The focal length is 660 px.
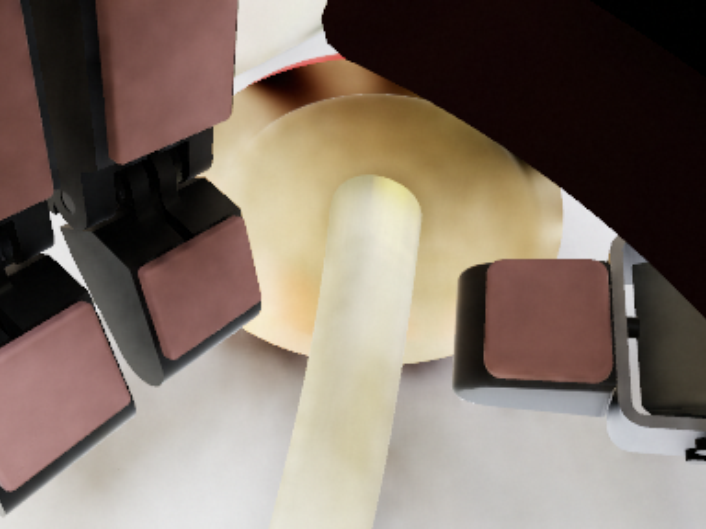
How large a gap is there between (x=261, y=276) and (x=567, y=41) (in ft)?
0.57

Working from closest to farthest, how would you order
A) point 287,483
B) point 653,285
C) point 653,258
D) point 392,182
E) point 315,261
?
1. point 653,258
2. point 653,285
3. point 287,483
4. point 392,182
5. point 315,261

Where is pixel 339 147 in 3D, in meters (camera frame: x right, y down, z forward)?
(-0.004, -0.031, 0.174)

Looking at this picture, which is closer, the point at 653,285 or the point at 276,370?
the point at 653,285

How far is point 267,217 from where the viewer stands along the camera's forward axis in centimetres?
18.9

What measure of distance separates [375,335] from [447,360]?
52 mm

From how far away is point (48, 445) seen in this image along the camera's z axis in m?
0.10

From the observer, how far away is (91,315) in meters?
0.10

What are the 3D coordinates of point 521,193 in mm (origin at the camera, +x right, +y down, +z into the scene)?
(43, -18, 171)

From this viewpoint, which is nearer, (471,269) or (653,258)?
(653,258)

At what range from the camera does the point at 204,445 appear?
19.8 cm

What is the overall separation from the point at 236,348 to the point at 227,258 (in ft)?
0.30

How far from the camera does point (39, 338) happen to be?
3.77 inches

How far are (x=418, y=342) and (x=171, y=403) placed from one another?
7.8 centimetres

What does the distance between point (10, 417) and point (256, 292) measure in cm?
5.0

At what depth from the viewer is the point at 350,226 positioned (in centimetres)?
17.3

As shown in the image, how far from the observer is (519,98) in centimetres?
1.9

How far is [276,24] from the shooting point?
228 mm

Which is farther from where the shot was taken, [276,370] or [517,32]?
[276,370]

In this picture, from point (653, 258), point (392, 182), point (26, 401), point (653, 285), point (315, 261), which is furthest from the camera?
point (315, 261)

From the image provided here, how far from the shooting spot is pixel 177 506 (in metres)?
0.19

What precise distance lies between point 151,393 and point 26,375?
0.11 metres

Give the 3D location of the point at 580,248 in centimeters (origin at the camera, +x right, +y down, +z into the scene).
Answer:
(7.4, -0.5, 22.1)
